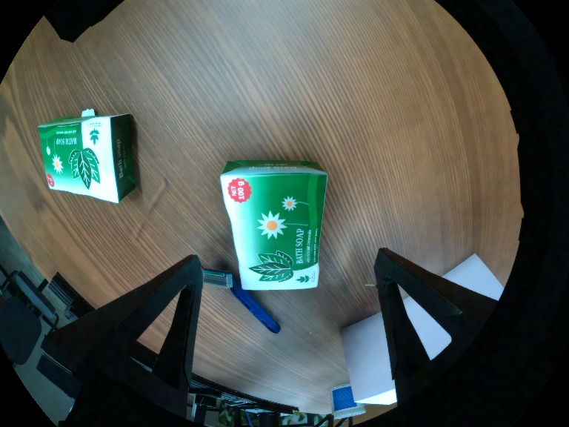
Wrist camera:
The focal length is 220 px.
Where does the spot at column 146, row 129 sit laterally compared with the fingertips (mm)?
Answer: 88 to the left
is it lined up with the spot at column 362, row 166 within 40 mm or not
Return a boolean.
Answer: false
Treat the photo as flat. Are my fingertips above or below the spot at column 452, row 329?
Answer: above
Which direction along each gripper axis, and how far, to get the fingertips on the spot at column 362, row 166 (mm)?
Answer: 50 to the right / 33 up / 51 forward
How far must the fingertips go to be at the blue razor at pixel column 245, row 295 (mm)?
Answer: 92
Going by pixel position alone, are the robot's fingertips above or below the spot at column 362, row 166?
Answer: below
